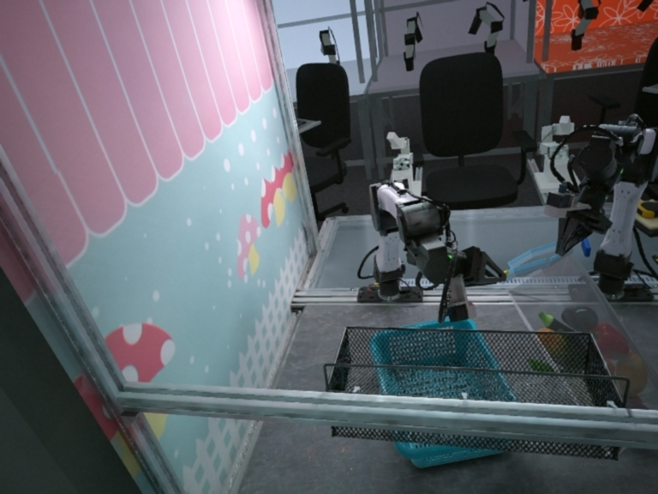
The camera depth at the spot at [24, 308] is 730 mm.
Looking at the spot at [74, 400] and the black wire mesh basket at [343, 365], what sits nearer the lens is the black wire mesh basket at [343, 365].
The camera is separated from the spot at [243, 260] by 1170 mm.
